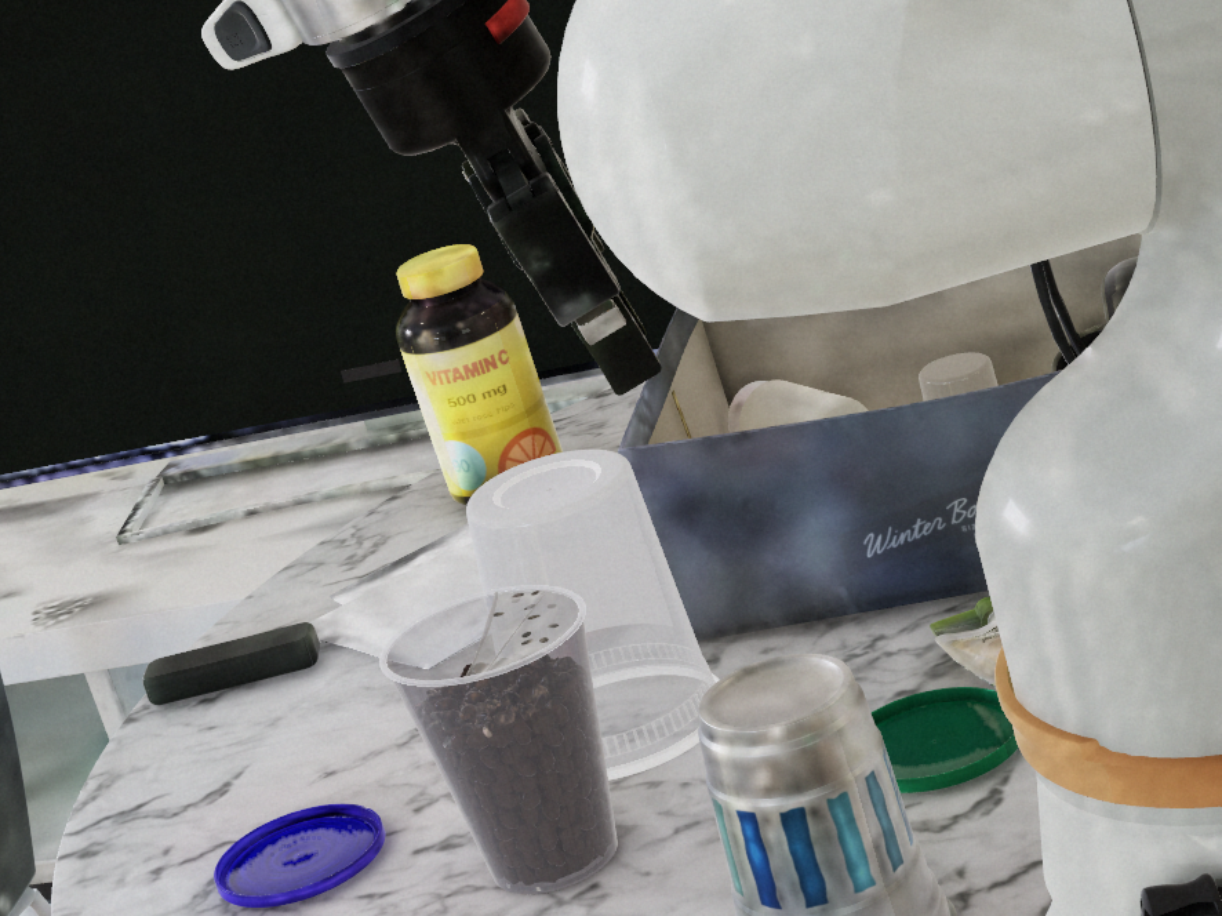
Query: I'd like to know the distance between the cup at (811, 791) and the black block at (273, 650). A rough figure will do.
Result: ~2 ft
